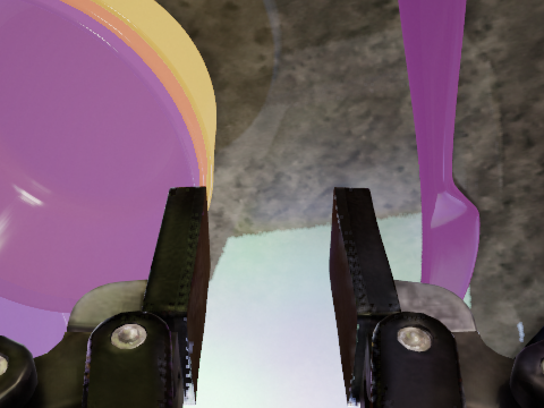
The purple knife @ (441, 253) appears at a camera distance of 27.5 cm.
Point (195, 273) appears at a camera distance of 11.4 cm.
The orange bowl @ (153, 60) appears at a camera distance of 19.7 cm.
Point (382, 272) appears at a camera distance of 11.2 cm.
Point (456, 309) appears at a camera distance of 10.9 cm.
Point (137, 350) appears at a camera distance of 9.3 cm.
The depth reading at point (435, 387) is 8.8 cm.
